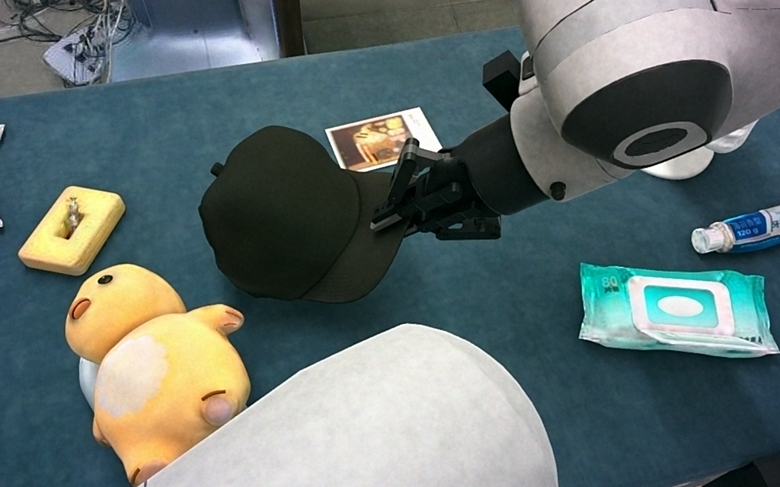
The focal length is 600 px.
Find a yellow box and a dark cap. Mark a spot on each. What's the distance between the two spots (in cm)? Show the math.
Yellow box: at (49, 253), depth ≈ 67.7 cm
Dark cap: at (324, 232), depth ≈ 57.0 cm
Difference across the image ≈ 32.5 cm
Depth difference = 67.7 - 57.0 = 10.7 cm
Distance = √(difference across the image² + depth difference²) = √(32.5² + 10.7²) = 34.2 cm
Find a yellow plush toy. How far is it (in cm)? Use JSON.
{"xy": [151, 372], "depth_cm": 46.9}
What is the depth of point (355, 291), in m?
0.56
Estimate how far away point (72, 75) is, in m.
2.02
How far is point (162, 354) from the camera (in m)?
0.48
